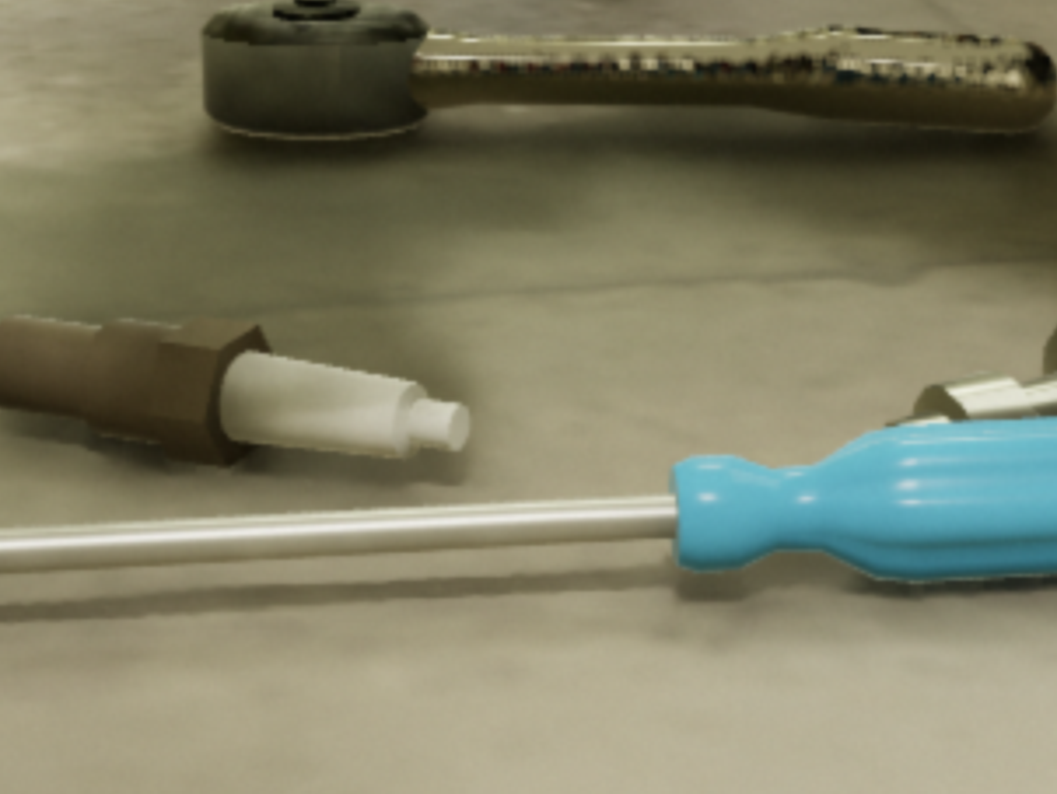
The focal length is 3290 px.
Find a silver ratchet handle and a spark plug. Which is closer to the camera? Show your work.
Silver ratchet handle: pixel (278, 61), depth ≈ 59.3 cm
Spark plug: pixel (124, 369), depth ≈ 43.4 cm
Compare the depths: 43.4 < 59.3
Closer to the camera: spark plug
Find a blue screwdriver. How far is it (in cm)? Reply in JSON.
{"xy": [918, 512], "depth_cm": 39.4}
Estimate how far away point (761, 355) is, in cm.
49.0
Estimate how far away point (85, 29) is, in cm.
68.2
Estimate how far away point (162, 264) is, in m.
0.525
